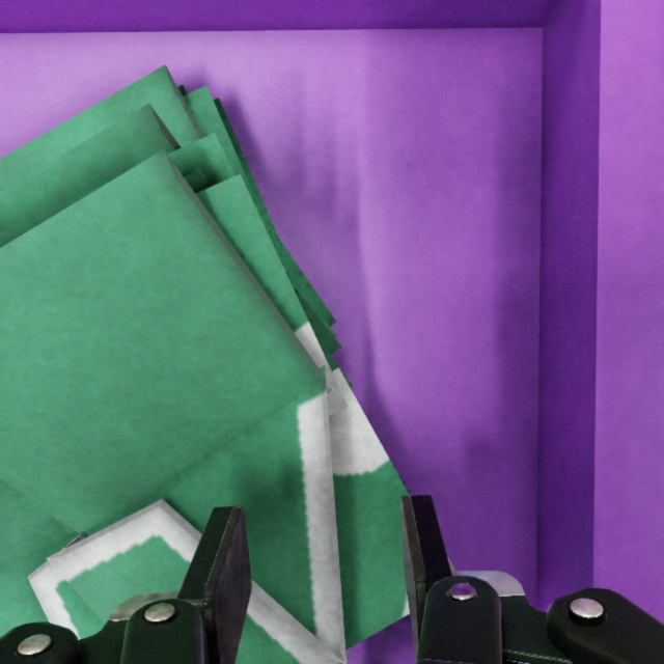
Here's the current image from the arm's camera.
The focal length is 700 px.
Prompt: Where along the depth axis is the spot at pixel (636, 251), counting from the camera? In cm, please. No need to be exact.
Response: 18 centimetres

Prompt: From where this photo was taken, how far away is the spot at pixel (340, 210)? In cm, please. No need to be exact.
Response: 23 centimetres

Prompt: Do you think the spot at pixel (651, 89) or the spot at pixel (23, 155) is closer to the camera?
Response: the spot at pixel (651, 89)

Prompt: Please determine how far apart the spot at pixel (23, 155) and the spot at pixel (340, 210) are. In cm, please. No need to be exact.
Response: 10 centimetres

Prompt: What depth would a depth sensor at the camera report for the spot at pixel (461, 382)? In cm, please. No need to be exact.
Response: 23 centimetres

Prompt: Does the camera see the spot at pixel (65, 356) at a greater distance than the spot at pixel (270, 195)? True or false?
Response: false

